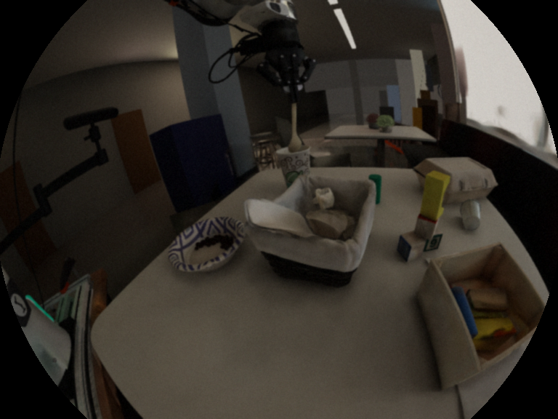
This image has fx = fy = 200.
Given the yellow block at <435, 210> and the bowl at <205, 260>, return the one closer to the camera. The yellow block.
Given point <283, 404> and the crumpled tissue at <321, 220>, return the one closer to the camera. Point <283, 404>.
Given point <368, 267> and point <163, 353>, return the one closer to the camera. Point <163, 353>.
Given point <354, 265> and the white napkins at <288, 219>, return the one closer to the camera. Point <354, 265>.
